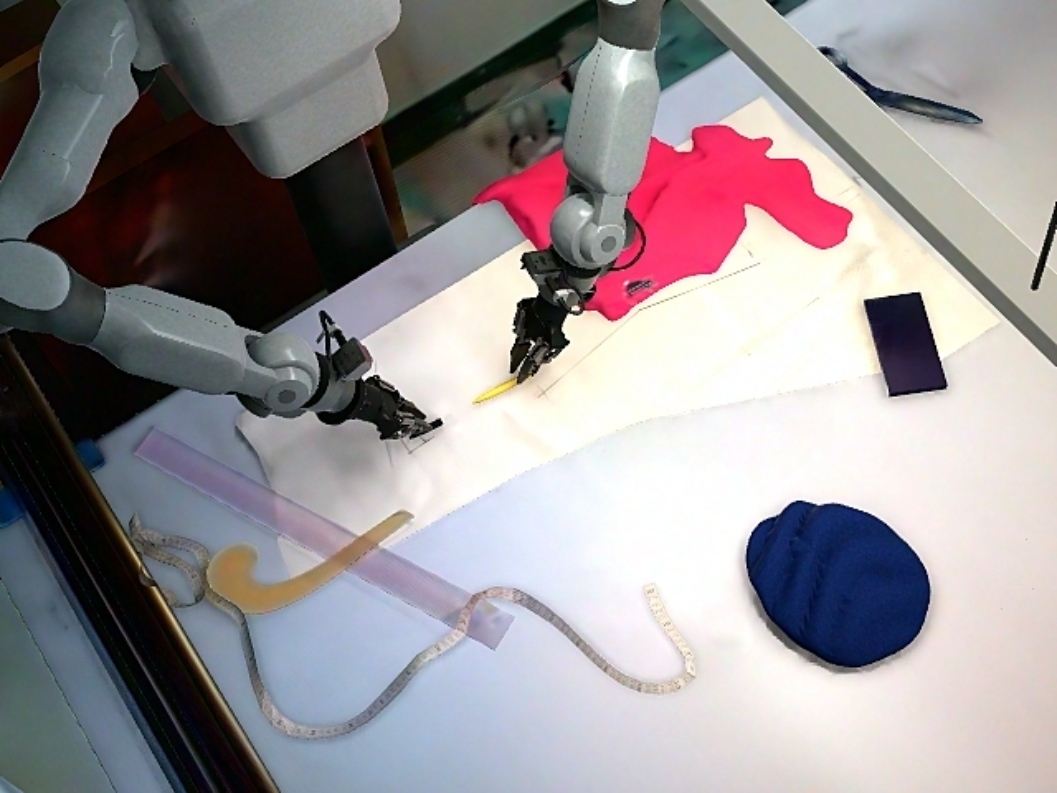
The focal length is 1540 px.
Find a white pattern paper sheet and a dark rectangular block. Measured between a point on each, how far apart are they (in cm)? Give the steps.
White pattern paper sheet: pixel (785, 319), depth ≈ 220.4 cm
Dark rectangular block: pixel (917, 349), depth ≈ 214.2 cm
Offset in the image plane ≈ 17.9 cm
Depth offset = 220.4 - 214.2 = 6.2 cm
Distance = √(offset in the image plane² + depth offset²) = √(17.9² + 6.2²) = 18.9 cm
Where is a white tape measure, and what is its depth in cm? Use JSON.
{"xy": [364, 717], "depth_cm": 197.2}
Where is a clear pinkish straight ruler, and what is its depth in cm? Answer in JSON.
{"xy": [253, 501], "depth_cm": 215.0}
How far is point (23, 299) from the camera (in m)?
1.655
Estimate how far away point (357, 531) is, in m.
2.111
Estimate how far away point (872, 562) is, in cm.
195.9
